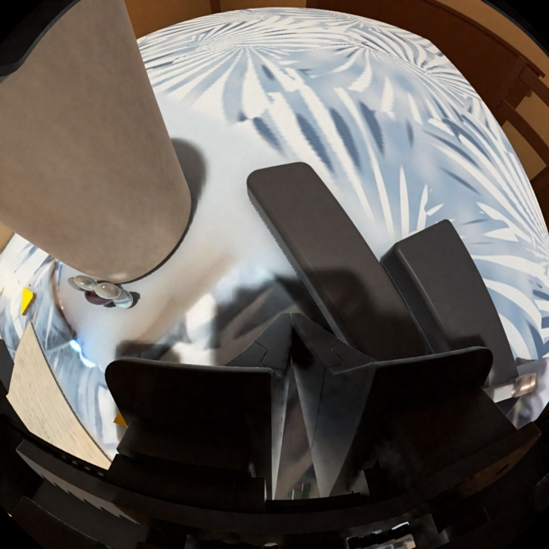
1. How far into the scene is the chair at (495, 102), counting from the camera? Answer in cm.
about 48.3 cm
2. Point (303, 253) vs point (133, 205): is the first one farther from the camera?
yep
3. Guess how far the black case at (439, 295) is from the lens. Answer in cm.
about 10.1 cm
